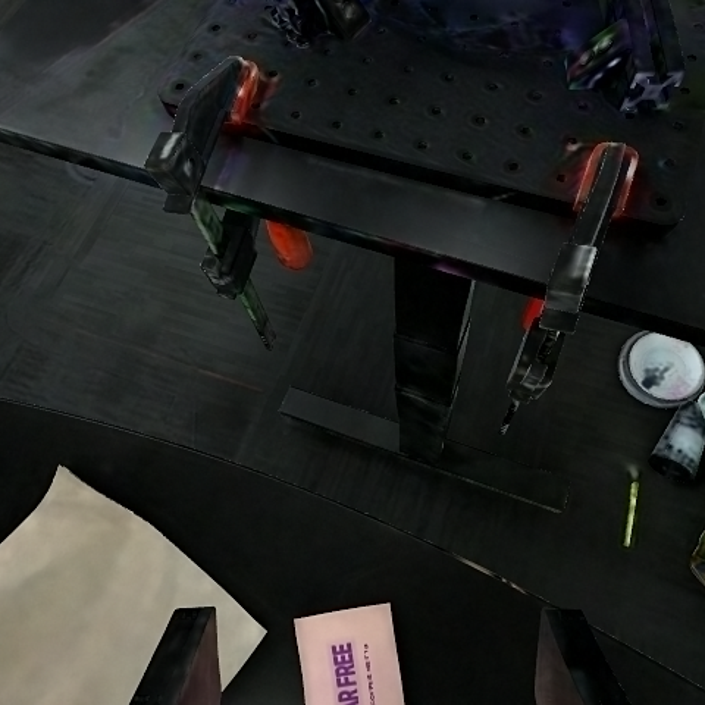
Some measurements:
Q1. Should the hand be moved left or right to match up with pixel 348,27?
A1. left

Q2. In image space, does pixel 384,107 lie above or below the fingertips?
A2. above

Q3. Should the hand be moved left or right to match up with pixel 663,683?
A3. right

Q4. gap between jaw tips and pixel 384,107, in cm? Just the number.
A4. 28.6

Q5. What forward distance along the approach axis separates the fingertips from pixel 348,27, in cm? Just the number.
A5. 28.0

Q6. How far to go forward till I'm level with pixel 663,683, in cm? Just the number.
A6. 6.7

